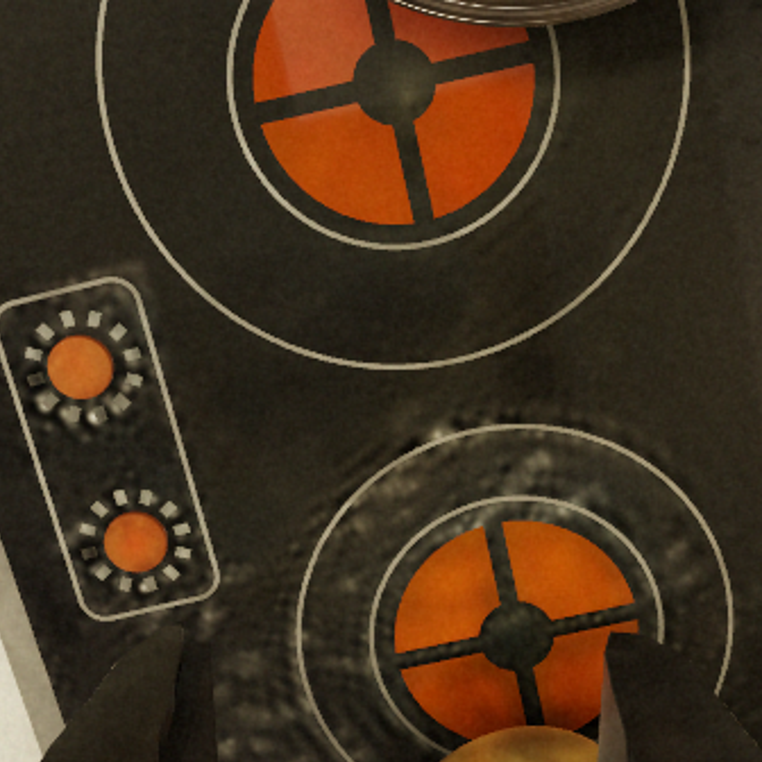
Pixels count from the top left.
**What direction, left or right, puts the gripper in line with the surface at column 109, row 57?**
Left

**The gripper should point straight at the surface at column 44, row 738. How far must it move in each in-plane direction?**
Left 7.6 centimetres / down 5.7 centimetres

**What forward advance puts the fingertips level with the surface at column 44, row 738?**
~7.1 centimetres

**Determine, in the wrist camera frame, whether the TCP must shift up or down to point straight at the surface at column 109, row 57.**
Up

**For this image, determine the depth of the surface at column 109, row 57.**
~22.5 centimetres

